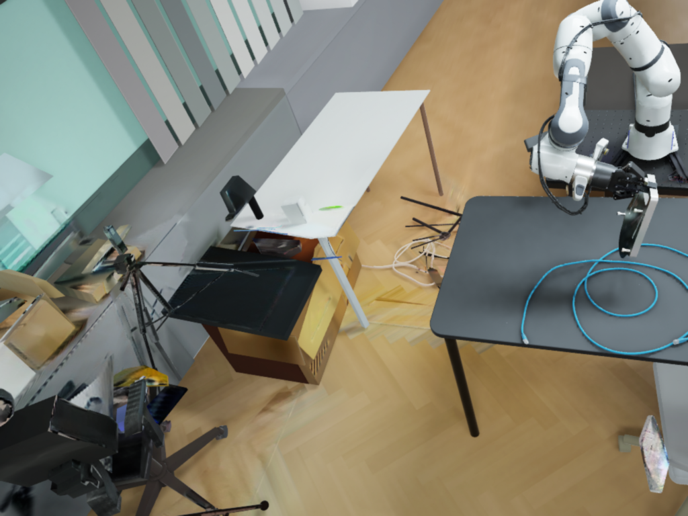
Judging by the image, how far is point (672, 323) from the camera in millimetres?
1796

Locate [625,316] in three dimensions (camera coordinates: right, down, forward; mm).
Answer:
(869, 179, 1851)

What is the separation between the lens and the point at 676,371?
2.01 meters

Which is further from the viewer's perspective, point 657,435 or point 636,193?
point 636,193

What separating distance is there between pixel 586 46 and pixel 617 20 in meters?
0.12

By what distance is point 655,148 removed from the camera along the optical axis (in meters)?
2.17

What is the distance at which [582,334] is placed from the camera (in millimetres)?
1855

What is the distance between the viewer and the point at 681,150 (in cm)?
225.4

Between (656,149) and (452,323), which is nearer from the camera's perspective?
(452,323)

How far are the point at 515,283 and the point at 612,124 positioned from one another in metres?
0.91

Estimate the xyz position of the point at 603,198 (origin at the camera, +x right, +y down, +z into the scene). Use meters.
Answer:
(0.959, -0.220, 2.222)

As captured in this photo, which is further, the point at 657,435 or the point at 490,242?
the point at 490,242

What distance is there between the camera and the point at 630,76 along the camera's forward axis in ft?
8.75

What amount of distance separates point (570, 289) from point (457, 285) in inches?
14.87

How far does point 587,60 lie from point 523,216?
2.181ft

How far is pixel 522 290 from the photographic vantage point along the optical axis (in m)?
2.04

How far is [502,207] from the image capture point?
2.34 metres
